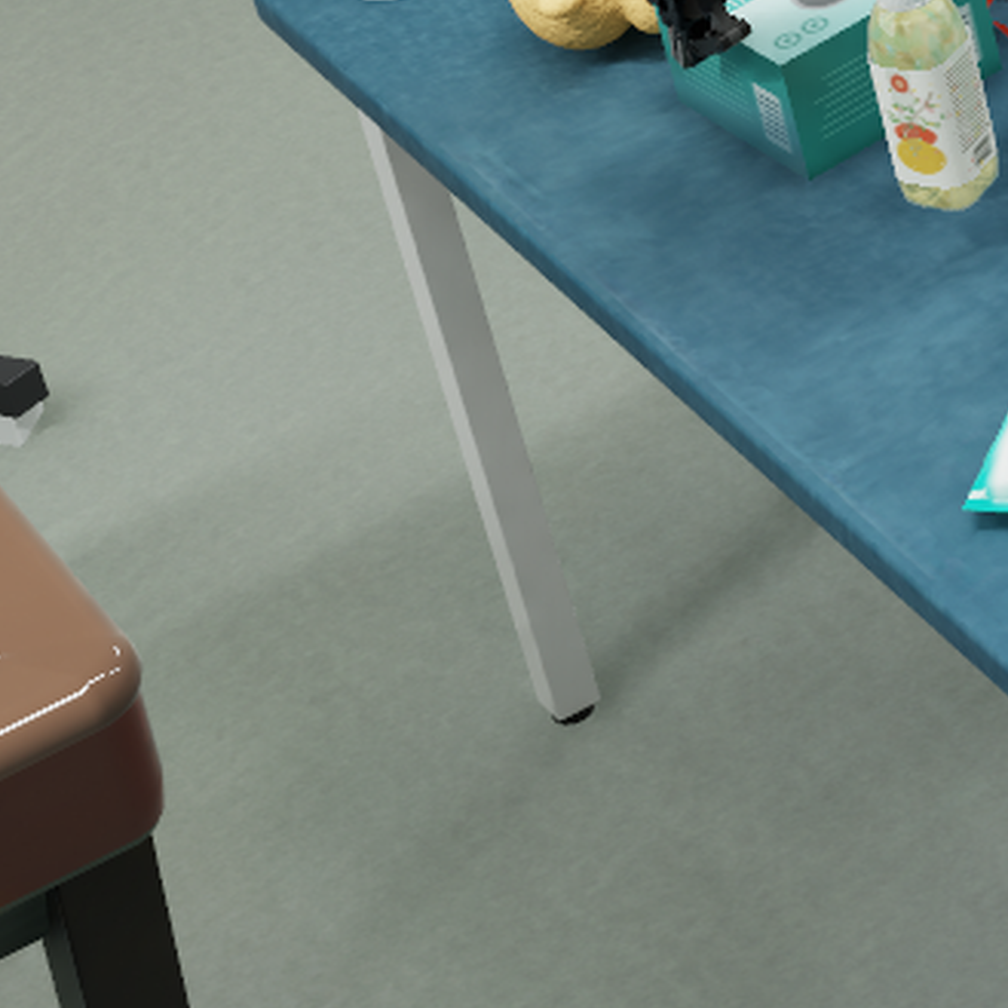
<question>Do you know how wide the drink bottle at pixel (917, 65) is in m? Leave out the unit.</question>
<answer>0.07</answer>
<question>For this image, determine the depth of the drink bottle at pixel (917, 65). Give it in m. Leave out the unit.</question>
<answer>3.84</answer>
